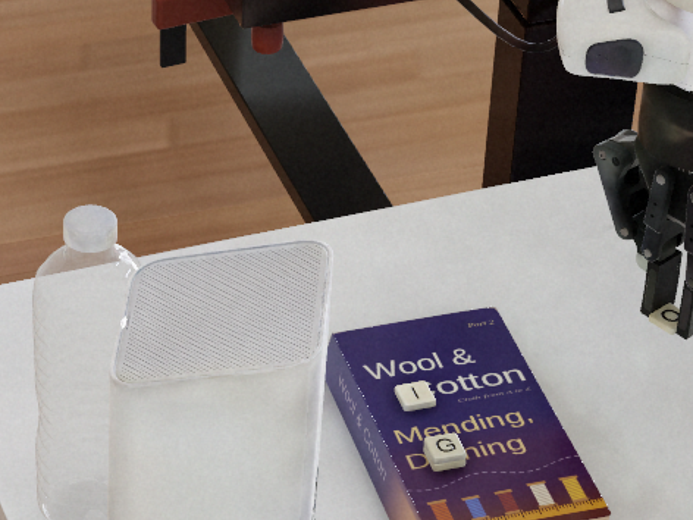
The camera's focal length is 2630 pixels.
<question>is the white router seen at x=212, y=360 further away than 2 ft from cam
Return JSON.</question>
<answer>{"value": true}</answer>
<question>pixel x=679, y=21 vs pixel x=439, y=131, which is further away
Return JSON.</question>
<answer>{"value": "pixel x=439, y=131"}</answer>
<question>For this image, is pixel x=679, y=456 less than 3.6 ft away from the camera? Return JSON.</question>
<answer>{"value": false}</answer>
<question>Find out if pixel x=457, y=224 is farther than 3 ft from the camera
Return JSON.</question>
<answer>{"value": true}</answer>
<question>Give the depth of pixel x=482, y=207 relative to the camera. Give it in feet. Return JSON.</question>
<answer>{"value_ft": 5.6}</answer>
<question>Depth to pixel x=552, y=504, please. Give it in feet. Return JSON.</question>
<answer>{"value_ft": 4.7}</answer>
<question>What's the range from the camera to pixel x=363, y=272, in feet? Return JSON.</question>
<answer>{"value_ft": 5.4}</answer>
